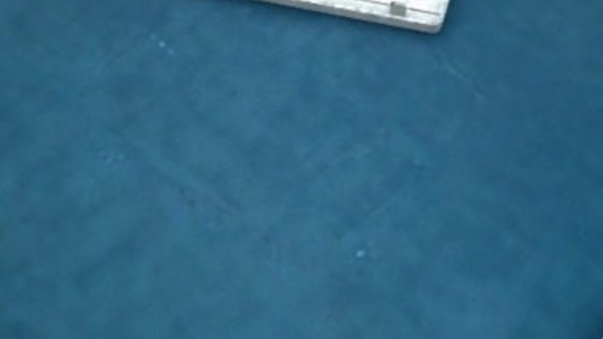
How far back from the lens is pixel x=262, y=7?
27.6 inches.
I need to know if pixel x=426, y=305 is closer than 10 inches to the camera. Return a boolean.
False
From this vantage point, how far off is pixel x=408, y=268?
24.1 inches.
